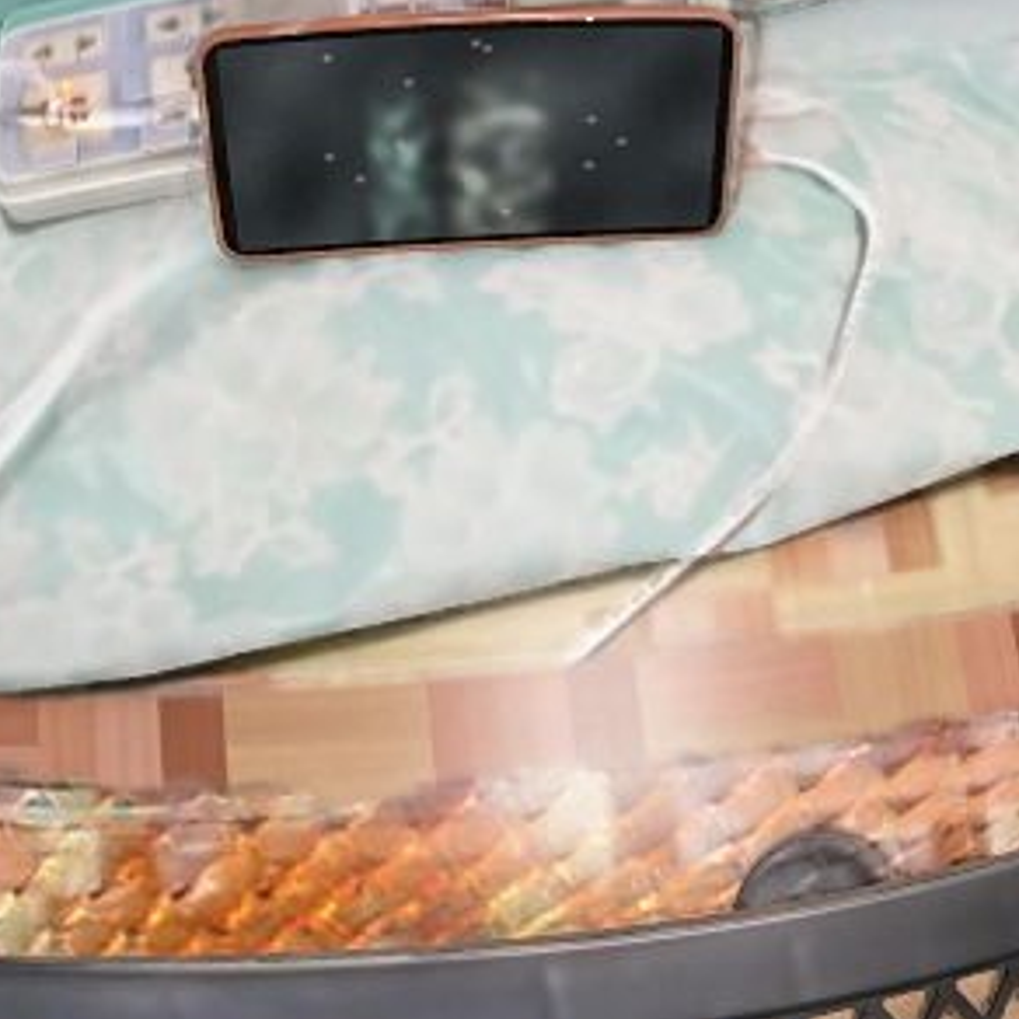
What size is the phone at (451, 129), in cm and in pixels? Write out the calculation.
Actual size ≈ 16.1 cm
Opposite edges: (202, 143), (735, 115)
Size in the image = √((735 - 202)² + (143 - 115)²) = 534 px
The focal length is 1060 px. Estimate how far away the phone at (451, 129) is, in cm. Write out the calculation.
Depth = focal length × actual size / size in the image = 1060 × 16.1 / 534 = 32.0 cm
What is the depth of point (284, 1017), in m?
0.15
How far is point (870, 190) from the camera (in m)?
0.34
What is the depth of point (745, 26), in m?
0.37
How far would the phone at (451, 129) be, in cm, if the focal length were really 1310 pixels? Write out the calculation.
Depth = focal length × actual size / size in the image = 1310 × 16.1 / 534 = 39.5 cm
